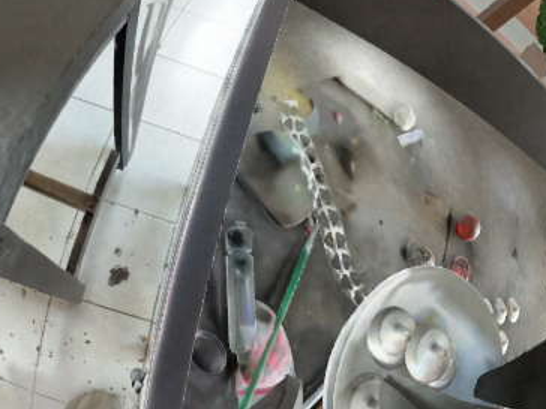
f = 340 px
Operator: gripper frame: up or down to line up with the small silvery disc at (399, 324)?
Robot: To aim directly at the small silvery disc at (399, 324), the end effector must shift, in its own frame, down.
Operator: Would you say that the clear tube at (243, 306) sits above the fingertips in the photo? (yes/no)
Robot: Yes.
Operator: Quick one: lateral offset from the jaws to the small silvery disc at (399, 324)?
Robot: Should be 1.2 in to the right.
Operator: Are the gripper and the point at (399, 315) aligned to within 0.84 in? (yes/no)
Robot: no
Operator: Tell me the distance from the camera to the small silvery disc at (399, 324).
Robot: About 5.5 in from the camera.
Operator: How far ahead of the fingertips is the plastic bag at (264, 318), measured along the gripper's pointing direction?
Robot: It's 4.0 in.
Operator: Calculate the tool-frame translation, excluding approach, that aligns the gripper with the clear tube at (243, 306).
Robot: Move the gripper 2.0 in to the left and 2.4 in down.
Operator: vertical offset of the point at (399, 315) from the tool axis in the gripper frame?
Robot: In the end effector's frame, the vertical correction needed to align with the point at (399, 315) is 1.0 in down.
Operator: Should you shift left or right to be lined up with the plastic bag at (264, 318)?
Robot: Pretty sure it's left.
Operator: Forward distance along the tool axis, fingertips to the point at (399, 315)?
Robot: About 2.0 in.
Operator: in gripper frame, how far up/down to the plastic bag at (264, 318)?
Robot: You'd move 2.8 in down.
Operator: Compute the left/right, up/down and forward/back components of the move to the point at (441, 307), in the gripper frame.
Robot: Using the gripper's own axes, the move from the fingertips to the point at (441, 307) is 2.2 in to the right, 1.2 in down and 2.4 in forward.
